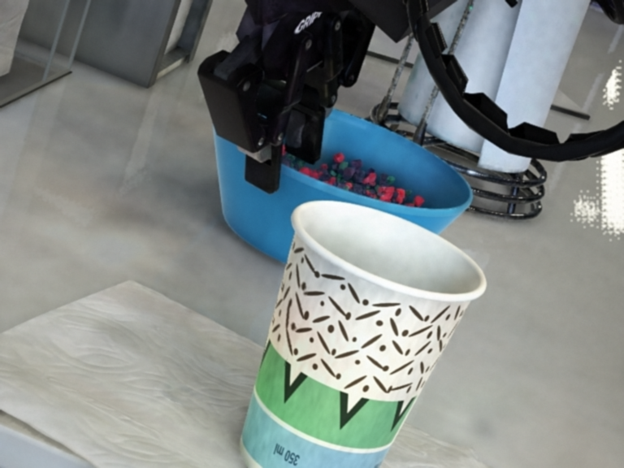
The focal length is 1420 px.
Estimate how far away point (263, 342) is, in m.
0.759
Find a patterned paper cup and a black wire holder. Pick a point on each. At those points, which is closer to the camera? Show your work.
Patterned paper cup: at (359, 341), depth ~ 58.4 cm
Black wire holder: at (507, 176), depth ~ 123.7 cm
Compare the depths: 58.4 < 123.7
Answer: patterned paper cup
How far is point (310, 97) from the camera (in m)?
0.815
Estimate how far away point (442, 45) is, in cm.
61.5
